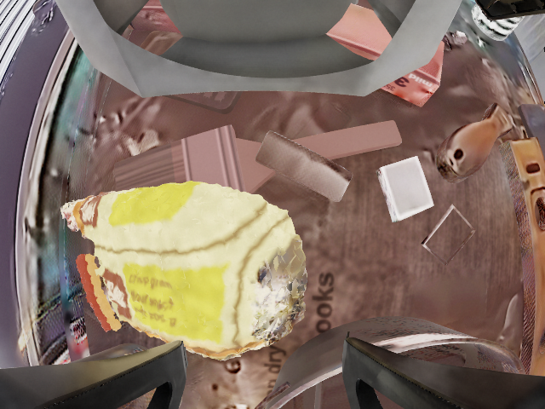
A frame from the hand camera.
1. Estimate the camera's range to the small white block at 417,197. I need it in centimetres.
18.1 centimetres.
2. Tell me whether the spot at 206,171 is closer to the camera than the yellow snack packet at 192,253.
No.
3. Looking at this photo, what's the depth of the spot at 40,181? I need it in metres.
0.151 metres.
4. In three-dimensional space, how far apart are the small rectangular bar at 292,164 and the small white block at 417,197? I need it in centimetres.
10.1 centimetres.
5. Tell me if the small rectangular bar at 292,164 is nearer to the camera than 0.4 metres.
Yes.
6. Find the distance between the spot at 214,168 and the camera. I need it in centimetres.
19.9 centimetres.
